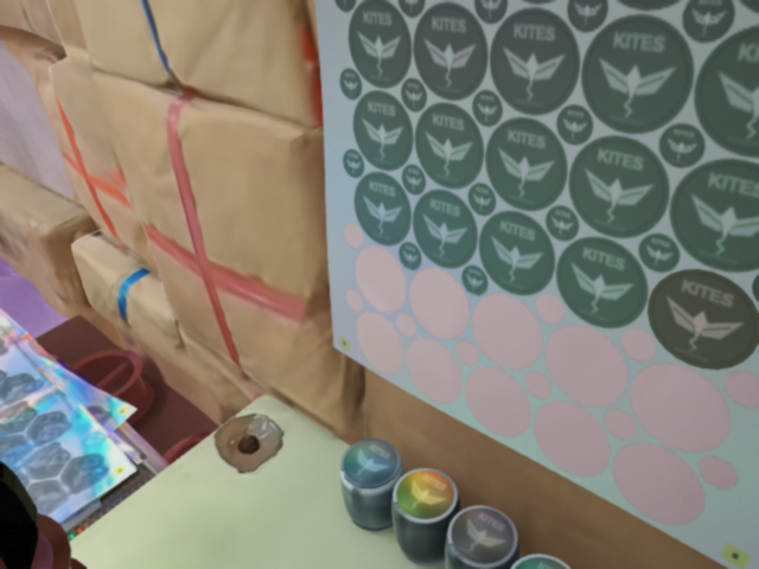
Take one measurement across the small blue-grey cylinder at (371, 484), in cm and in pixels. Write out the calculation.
Real size ~ 8.4 cm
Edges: (371, 438), (371, 530)
Size in pixels = 530 - 438 = 92 px
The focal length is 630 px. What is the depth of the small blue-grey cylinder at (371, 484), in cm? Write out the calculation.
Depth = focal length * real size / size in pixels = 630 * 8.4 / 92 = 57.5 cm
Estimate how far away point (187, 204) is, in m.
0.643
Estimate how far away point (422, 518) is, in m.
0.513
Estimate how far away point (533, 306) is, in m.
0.362
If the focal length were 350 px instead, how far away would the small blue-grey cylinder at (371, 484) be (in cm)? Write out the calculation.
Depth = focal length * real size / size in pixels = 350 * 8.4 / 92 = 32.0 cm
